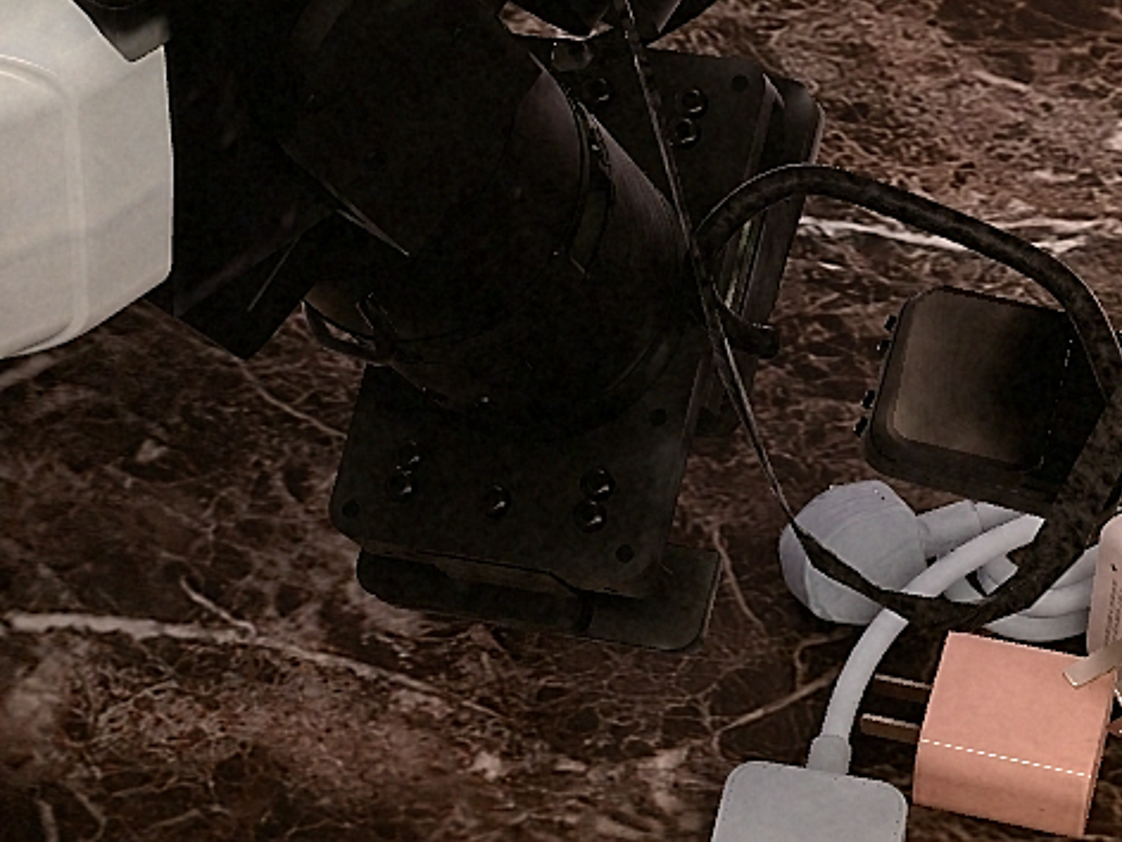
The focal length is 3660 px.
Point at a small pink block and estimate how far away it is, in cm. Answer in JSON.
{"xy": [1035, 738], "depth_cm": 87.1}
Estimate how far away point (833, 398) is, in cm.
98.2
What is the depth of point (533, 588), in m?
0.681
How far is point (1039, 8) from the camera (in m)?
1.090
